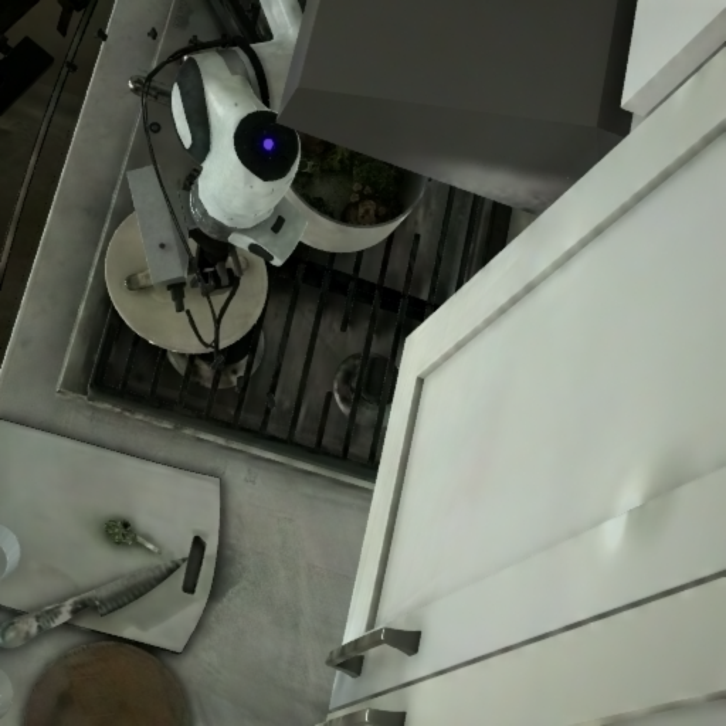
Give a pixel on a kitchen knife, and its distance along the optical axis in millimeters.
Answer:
(135, 590), 1857 millimeters

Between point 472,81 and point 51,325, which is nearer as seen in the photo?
point 472,81

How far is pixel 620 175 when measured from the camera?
108.4cm

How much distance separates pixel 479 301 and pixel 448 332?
67 mm

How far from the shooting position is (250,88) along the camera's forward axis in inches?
64.80

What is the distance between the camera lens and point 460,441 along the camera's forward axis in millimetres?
1264

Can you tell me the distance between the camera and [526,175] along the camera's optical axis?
122.2cm

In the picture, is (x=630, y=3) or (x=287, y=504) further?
(x=287, y=504)

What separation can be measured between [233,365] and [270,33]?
0.49 metres

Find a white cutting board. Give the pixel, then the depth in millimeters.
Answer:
[168,514], 1901 millimeters

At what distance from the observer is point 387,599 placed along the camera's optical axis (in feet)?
4.33

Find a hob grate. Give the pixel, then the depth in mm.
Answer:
(121, 400), 1886 mm

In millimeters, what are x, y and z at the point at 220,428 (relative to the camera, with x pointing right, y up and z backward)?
(-172, -79, -1916)

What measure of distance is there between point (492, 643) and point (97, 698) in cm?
88.1

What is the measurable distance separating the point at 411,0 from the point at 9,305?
6.073 ft

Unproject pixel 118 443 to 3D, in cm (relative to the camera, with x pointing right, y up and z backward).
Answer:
(-29.5, -9.7, -191.8)

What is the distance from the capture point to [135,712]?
5.965 feet

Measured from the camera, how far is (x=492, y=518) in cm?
113.9

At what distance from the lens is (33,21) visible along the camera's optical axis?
10.165 ft

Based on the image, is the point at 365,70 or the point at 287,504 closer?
the point at 365,70
